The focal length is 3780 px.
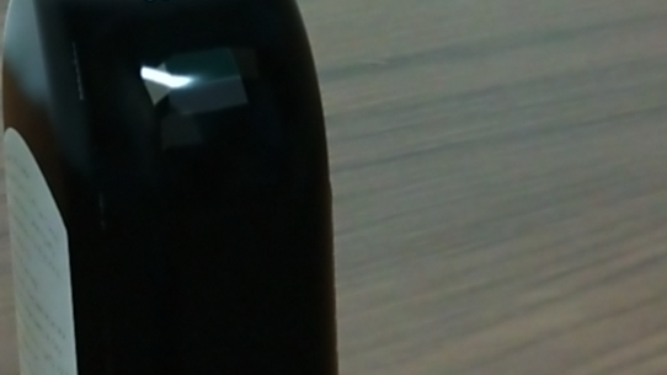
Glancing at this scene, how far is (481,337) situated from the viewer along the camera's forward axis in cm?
55.0

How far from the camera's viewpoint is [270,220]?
0.407 m

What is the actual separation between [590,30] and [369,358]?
0.182 meters

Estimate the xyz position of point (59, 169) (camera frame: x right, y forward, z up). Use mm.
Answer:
(-30, 409, 2)

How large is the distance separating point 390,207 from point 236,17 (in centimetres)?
20.5

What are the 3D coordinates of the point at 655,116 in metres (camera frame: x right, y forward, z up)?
(0.056, 0.655, 0.012)

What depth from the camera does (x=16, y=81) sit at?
1.390ft

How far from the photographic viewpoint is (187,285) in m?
0.406

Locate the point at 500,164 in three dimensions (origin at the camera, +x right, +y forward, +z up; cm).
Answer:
(2.8, 63.2, 0.4)

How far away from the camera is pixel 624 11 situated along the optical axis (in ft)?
2.374

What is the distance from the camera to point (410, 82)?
682 millimetres

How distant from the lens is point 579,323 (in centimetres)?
55.3

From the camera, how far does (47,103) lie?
0.411 m

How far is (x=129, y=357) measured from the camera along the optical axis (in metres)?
0.409

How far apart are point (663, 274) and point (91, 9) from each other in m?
0.184

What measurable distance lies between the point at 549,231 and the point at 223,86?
197 millimetres
